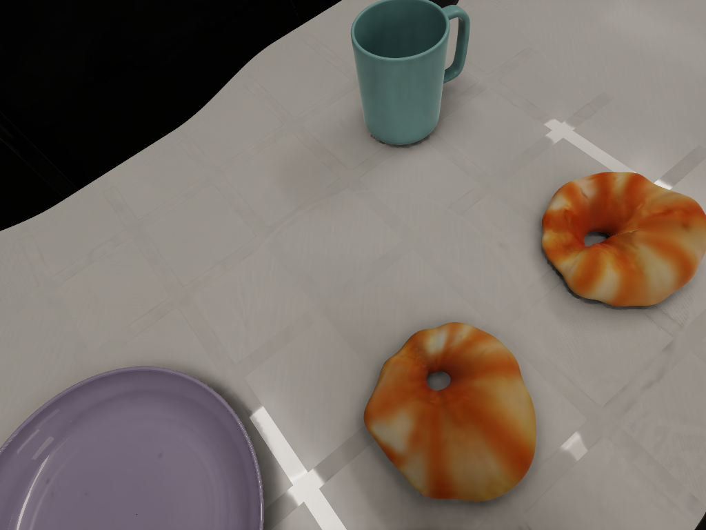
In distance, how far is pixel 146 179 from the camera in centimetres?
43.4

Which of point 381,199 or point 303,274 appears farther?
point 381,199

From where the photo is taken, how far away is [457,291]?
1.130ft

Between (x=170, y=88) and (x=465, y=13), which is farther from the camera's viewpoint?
(x=170, y=88)

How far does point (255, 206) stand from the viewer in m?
0.404

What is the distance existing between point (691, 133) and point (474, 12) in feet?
0.835

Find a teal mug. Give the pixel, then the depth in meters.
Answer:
(394,81), 0.346 meters

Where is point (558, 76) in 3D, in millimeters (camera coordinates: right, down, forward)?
(202, -185, 436)

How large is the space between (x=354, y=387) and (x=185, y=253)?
0.627ft

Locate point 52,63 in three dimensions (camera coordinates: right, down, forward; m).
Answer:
(-0.378, -0.253, 0.558)

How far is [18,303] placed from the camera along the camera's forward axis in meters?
0.384

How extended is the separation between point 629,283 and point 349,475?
0.751 feet

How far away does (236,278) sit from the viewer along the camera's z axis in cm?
37.2

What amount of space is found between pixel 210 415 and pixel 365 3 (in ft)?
1.569

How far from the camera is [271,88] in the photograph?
473mm

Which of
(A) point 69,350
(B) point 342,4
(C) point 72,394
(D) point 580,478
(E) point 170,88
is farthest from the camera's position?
(E) point 170,88

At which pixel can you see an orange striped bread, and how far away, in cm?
(613, 273), 30.3 cm

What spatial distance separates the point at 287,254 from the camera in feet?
1.237

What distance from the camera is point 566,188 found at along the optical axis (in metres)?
0.348
